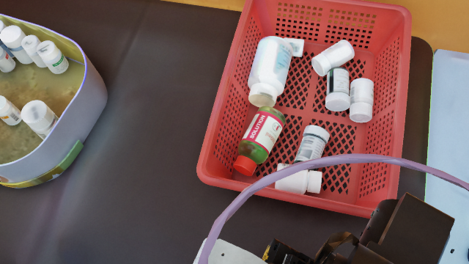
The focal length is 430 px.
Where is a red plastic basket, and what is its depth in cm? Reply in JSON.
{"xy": [381, 37], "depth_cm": 62.2}
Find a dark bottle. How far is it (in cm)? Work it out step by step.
Position in the image: (337, 89)
Endpoints: (337, 66), (337, 111)
Size in the image = 111 − 66 = 45 px
Actual size ≈ 6.1 cm
Depth = focal length × actual size / size in the image = 430 × 6.1 / 45 = 58.3 cm
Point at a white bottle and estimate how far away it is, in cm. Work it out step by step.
Position in the image: (363, 111)
Endpoints: (361, 77), (361, 122)
Size in the image = 122 − 77 = 45 px
Actual size ≈ 6.1 cm
Depth = focal length × actual size / size in the image = 430 × 6.1 / 45 = 58.3 cm
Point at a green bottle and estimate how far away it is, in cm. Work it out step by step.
Position in the image: (258, 135)
Endpoints: (241, 173), (275, 108)
Size in the image = √((275 − 241)² + (173 − 108)²) = 73 px
Actual size ≈ 9.5 cm
Depth = focal length × actual size / size in the image = 430 × 9.5 / 73 = 56.0 cm
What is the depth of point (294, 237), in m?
0.541
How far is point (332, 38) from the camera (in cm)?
64.5
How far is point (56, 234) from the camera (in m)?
0.564
